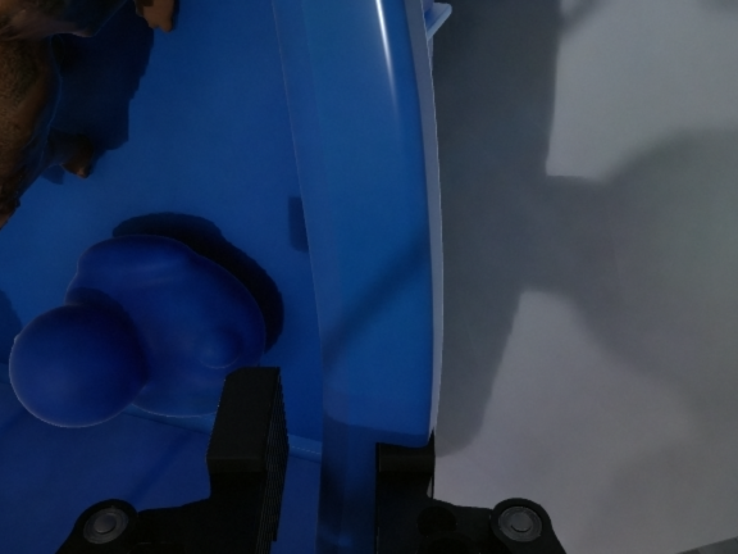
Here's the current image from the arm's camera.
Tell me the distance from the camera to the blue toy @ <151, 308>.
17.2 cm
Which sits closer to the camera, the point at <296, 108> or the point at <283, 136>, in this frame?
The point at <296, 108>
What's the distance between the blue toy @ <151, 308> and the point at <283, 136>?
4.8 cm
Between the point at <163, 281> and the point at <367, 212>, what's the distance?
9.8 cm
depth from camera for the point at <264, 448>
10.5 cm
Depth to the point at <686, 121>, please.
15.2 cm
